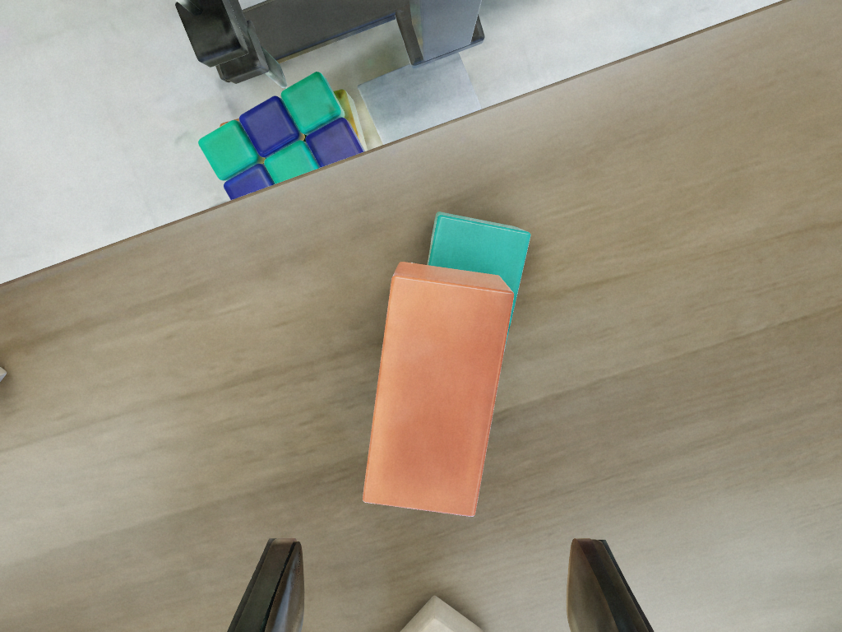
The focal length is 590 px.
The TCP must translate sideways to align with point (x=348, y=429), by 1.2 inches left.
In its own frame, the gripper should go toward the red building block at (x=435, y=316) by 0.0 inches right and 2.2 inches up.
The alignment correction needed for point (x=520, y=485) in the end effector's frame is 1.4 inches right and 1.2 inches down.
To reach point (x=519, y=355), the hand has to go right.
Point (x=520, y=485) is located 4.0 inches from the end effector's fingertips.
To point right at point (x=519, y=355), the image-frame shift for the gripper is up.
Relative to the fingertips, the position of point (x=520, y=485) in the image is higher.
